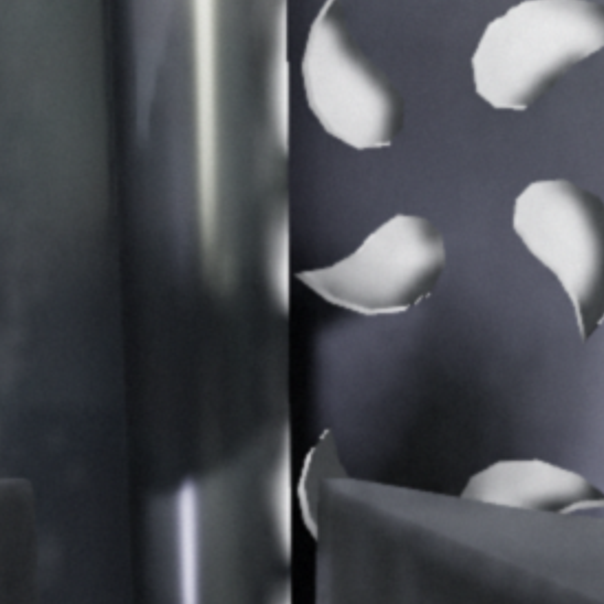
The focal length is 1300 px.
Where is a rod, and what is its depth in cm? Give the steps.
Location: (203, 314)
Edge pixels: (116, 254), (288, 252)
Size in pixels = √((288 − 116)² + (254 − 252)²) = 172 px
Physical size ≈ 1.2 cm
Depth = focal length × physical size ÷ size in pixels = 1300 × 1.2 ÷ 172 = 9.1 cm
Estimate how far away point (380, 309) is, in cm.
9.9
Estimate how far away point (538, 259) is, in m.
0.093
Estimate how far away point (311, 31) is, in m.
0.096
